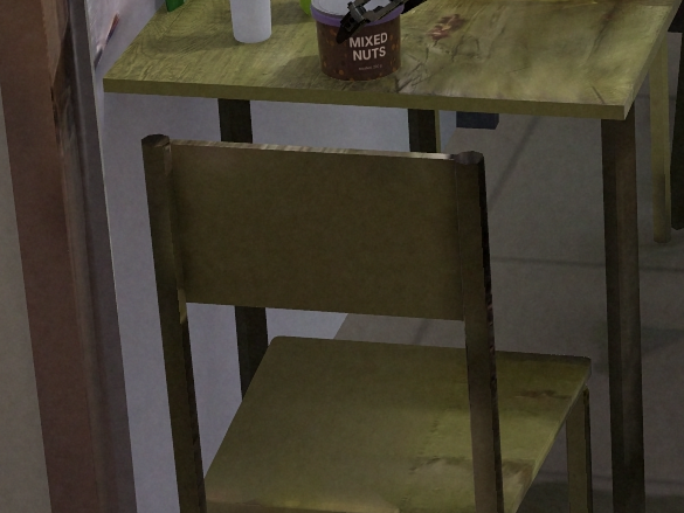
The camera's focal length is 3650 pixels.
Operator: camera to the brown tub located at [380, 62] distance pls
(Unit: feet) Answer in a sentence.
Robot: I'd estimate 13 ft.
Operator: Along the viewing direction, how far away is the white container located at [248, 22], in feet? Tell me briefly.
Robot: Roughly 13 ft.
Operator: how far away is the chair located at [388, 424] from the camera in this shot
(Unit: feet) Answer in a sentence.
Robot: I'd estimate 13 ft.
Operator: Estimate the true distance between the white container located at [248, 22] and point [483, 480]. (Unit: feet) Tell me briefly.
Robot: Best guess: 2 ft.
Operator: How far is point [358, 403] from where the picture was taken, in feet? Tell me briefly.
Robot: 13 ft.
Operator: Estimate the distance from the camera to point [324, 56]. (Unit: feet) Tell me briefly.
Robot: About 13 ft from the camera.
